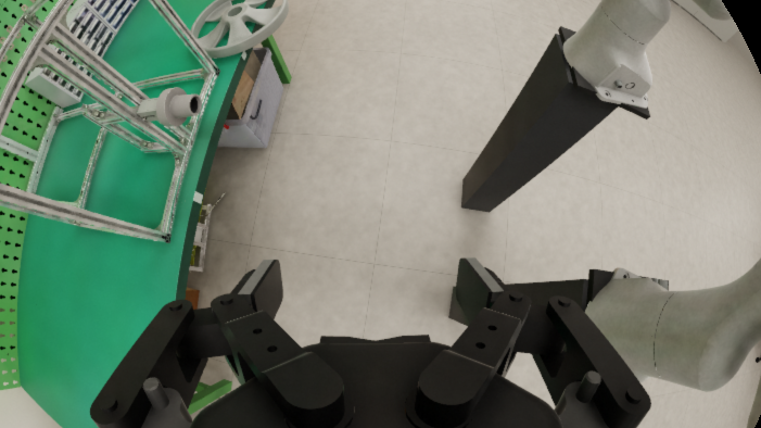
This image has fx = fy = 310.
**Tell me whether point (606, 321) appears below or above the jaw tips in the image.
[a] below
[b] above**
[a]

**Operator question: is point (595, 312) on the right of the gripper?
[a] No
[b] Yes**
[b]

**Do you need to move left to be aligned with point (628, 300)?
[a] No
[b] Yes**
[a]

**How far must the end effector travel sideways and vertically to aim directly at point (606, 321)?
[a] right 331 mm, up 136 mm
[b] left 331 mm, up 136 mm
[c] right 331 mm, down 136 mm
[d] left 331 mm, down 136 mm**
[c]

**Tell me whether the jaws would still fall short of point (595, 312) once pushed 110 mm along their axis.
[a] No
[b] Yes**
[b]

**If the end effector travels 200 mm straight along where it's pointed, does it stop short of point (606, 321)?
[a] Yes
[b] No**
[b]

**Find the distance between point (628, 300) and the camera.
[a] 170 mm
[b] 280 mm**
[b]

